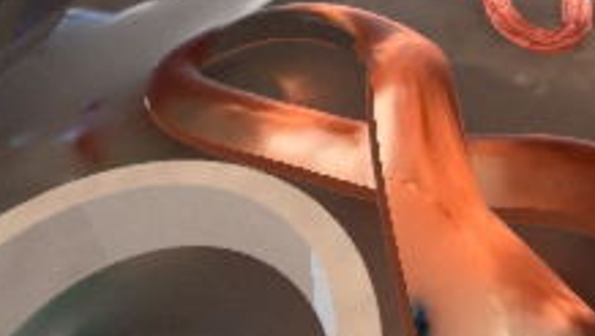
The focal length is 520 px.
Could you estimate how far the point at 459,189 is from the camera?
122 millimetres

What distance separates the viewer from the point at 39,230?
0.415 feet

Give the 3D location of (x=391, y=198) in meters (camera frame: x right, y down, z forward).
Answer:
(0.023, 0.006, 0.125)

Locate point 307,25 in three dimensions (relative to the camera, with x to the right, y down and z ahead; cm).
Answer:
(0.5, -5.8, 20.5)

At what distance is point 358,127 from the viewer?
5.98 inches

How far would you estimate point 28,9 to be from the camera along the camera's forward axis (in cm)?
19.4

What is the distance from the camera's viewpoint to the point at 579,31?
0.20 meters

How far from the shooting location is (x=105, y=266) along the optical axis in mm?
145

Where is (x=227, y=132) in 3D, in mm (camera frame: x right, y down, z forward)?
(-19, -12, 160)

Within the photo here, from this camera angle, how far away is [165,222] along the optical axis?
140 mm

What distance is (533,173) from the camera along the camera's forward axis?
13.2 centimetres

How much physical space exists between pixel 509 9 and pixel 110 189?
0.18 m

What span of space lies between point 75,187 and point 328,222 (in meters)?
0.06

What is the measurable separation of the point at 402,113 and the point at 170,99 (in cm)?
7.9

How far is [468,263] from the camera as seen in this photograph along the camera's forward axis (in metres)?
0.11
